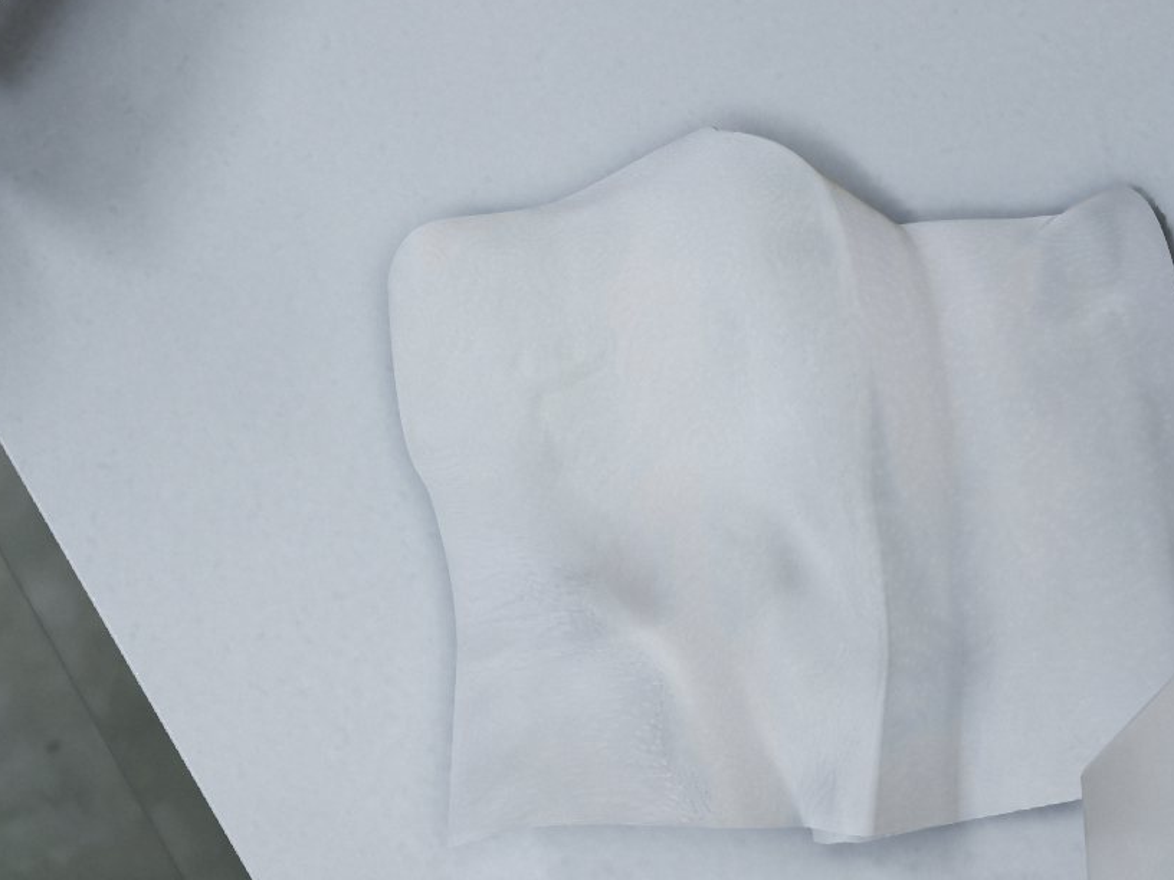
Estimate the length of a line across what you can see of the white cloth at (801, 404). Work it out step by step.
Real size ≈ 25.2 cm
Edge pixels: (772, 139), (851, 842)
Size in pixels = √((851 − 772)² + (842 − 139)²) = 707 px
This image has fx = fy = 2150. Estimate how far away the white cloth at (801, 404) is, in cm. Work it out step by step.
Depth = focal length × real size ÷ size in pixels = 2150 × 25.2 ÷ 707 = 76.6 cm
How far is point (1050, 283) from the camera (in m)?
0.764
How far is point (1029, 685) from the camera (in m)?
0.725
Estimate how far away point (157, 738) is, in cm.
164.3
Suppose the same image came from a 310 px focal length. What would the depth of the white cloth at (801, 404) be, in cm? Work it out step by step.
Depth = focal length × real size ÷ size in pixels = 310 × 25.2 ÷ 707 = 11.0 cm
